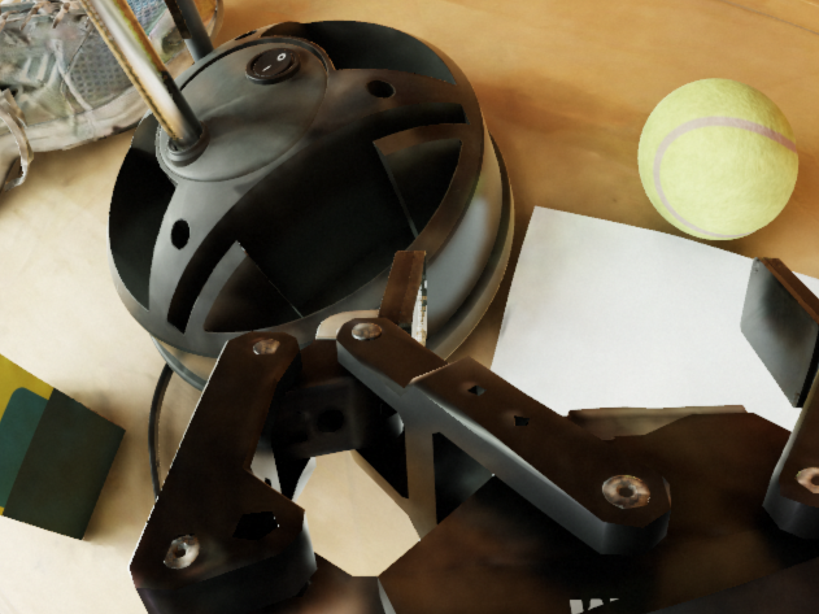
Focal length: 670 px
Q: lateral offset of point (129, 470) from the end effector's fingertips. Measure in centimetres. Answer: 17.6 cm to the left
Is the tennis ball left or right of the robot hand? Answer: Right
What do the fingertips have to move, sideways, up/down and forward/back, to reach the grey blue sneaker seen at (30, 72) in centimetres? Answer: 26.5 cm to the left, then 5.0 cm up, then 16.7 cm forward
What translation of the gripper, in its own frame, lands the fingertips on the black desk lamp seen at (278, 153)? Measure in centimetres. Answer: 8.9 cm to the left, then 2.2 cm up, then 4.7 cm forward
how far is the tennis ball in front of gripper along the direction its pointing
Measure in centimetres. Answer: Around 5.4 cm
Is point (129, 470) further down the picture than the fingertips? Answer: Yes
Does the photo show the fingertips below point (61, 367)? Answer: No
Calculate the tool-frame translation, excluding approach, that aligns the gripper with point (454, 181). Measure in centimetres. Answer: 3.4 cm to the left, then 0.6 cm up
